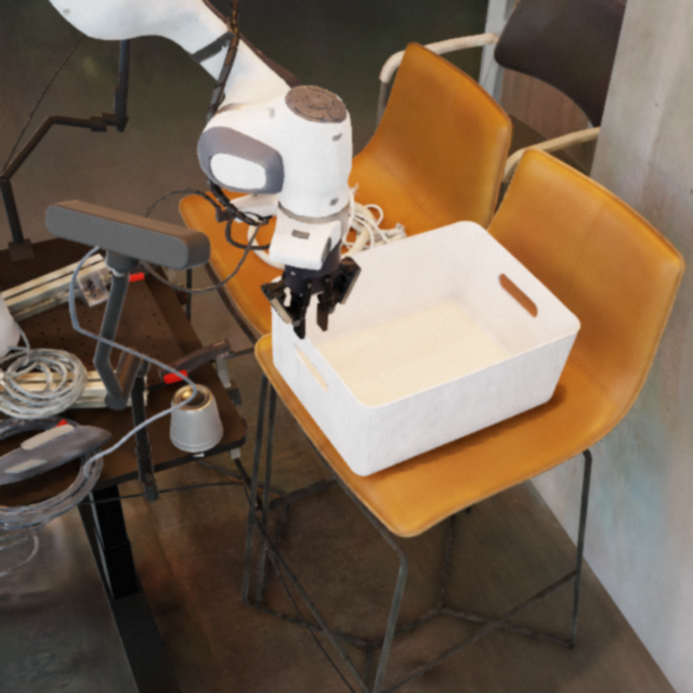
Straight-line distance, the white plastic bin @ (x=365, y=382) to the brown leather chair @ (x=569, y=253)? Round it.

roughly 0.4 meters

Give me the range from the camera to the thin white cord @ (x=354, y=217). Round it.

roughly 1.9 meters

Does the white plastic bin @ (x=365, y=382) fall at a range of less than 0.85 meters from the camera? Answer yes or no.

no

How far is the brown leather chair @ (x=569, y=253) from me, looking through this camera? Round it.

roughly 1.6 meters

